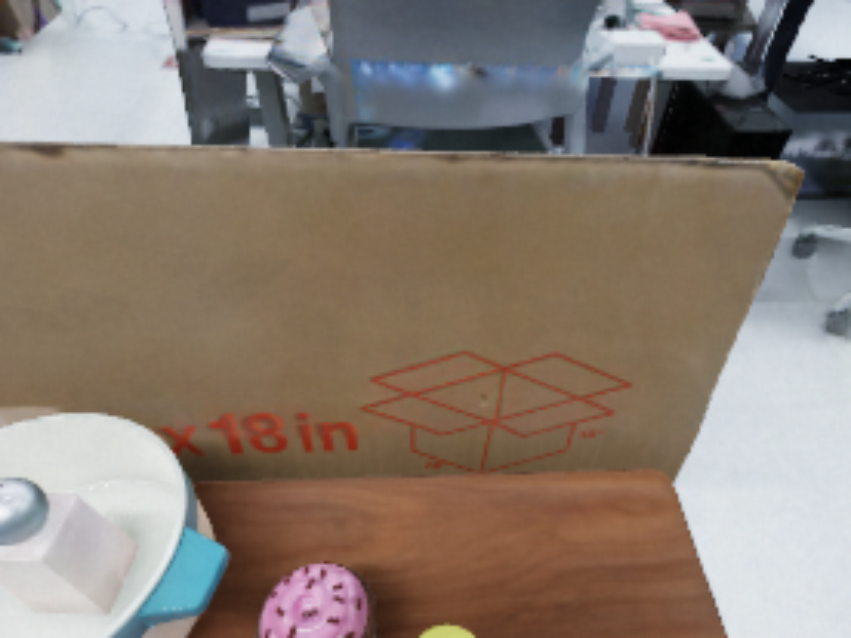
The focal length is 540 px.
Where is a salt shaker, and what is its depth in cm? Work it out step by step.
Position in the image: (23, 540)
Edge pixels: (9, 593), (83, 501)
Size in pixels = √((83 − 9)² + (593 − 501)²) = 118 px
Real size ≈ 4.9 cm
Distance from the camera = focal length × real size / size in pixels = 540 × 4.9 / 118 = 22.4 cm
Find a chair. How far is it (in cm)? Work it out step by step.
Position in the image: (417, 41)
Edge pixels: (265, 56), (591, 63)
Size in pixels = √((591 − 265)² + (63 − 56)²) = 326 px
Real size ≈ 58.3 cm
Distance from the camera = focal length × real size / size in pixels = 540 × 58.3 / 326 = 96.6 cm
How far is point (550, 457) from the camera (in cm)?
35.8
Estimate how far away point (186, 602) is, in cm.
20.5
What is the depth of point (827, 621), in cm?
102.5
